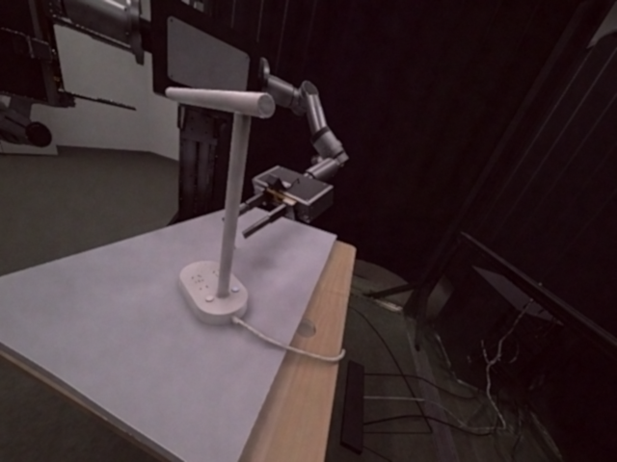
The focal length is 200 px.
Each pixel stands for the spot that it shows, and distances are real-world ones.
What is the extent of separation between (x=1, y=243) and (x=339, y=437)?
2137mm

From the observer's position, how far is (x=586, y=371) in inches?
32.86

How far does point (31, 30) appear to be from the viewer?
31.2 cm

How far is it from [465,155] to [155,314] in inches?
61.68

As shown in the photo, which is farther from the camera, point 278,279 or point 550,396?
point 550,396

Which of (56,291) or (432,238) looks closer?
(56,291)

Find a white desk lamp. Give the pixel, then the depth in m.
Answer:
[211, 304], 0.370 m

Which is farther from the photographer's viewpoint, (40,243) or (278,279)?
(40,243)

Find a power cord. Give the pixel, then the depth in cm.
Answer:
(254,331), 35.7 cm

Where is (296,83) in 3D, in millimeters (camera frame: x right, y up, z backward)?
(-79, 975, -1318)

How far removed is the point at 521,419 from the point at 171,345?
168.5cm

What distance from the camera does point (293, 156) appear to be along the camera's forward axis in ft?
4.773

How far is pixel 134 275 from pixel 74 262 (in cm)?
11.9

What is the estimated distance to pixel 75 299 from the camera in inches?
13.50

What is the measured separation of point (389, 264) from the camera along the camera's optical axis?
150.5 centimetres

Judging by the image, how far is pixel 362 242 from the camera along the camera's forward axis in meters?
1.504

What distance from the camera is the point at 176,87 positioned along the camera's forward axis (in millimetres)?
587

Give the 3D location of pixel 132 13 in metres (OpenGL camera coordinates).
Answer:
(-0.437, 0.540, -0.497)

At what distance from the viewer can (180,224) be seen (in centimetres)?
66.5
